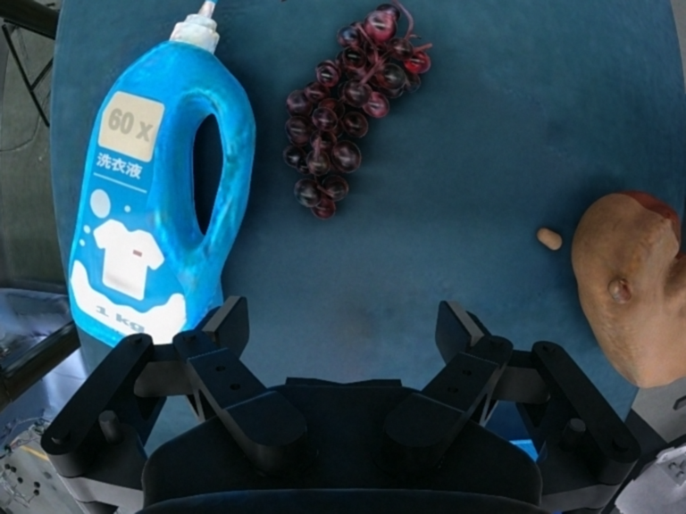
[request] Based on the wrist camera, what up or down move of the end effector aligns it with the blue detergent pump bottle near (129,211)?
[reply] Up 45 mm.
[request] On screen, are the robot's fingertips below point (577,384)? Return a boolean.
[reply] False.
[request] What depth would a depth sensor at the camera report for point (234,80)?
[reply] 191 mm.
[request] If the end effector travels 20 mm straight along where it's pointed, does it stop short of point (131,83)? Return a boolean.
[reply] True
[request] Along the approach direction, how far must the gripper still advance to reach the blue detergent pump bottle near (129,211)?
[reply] 40 mm.
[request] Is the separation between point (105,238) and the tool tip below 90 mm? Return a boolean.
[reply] False
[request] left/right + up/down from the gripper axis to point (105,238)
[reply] Left 154 mm, up 29 mm.
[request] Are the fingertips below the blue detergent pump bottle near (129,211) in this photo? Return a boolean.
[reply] True.
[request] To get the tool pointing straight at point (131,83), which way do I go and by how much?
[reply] Left 134 mm, up 128 mm.
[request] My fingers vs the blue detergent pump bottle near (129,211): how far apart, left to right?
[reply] Left 132 mm.
